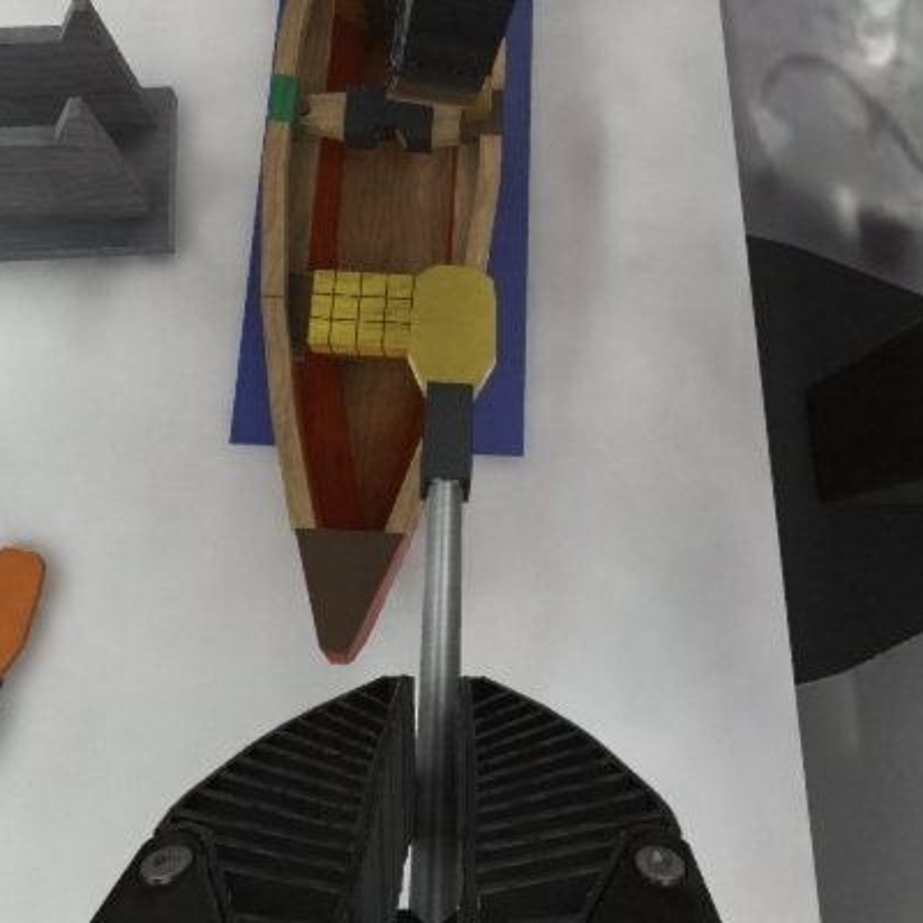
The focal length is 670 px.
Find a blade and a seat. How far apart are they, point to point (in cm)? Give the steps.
Blade: at (460, 312), depth ≈ 19.1 cm
Seat: at (381, 298), depth ≈ 25.6 cm
Offset in the image plane ≈ 3.7 cm
Depth offset = 25.6 − 19.1 = 6.5 cm
Total distance = √(offset in the image plane² + depth offset²) = √(3.7² + 6.5²) = 7.5 cm
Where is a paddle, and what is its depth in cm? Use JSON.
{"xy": [17, 601], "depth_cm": 27.3}
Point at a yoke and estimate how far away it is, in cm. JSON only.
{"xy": [421, 125], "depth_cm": 27.2}
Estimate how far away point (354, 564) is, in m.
0.223
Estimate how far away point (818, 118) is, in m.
1.224
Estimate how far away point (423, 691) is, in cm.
12.6
